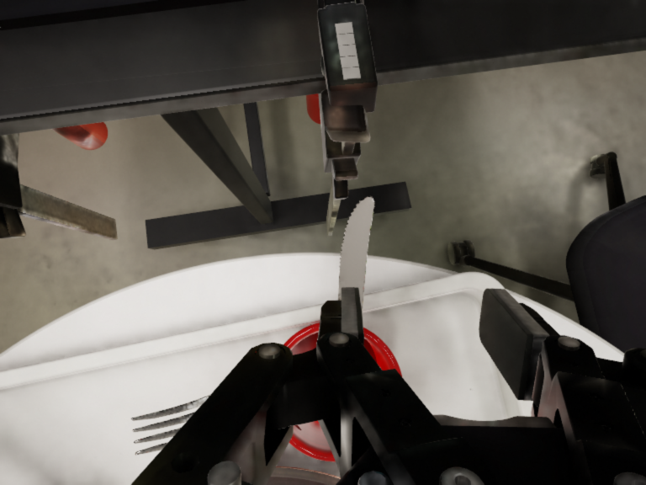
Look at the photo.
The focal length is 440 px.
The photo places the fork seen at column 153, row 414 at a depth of 24.4 centimeters.
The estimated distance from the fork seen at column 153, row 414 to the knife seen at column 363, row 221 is 15.7 centimeters.
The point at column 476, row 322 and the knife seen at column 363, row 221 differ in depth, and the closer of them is the knife seen at column 363, row 221.
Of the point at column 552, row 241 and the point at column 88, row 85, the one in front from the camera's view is the point at column 88, row 85.
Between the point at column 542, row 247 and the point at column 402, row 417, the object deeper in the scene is the point at column 542, row 247.
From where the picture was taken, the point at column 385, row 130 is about 115.2 centimeters away.
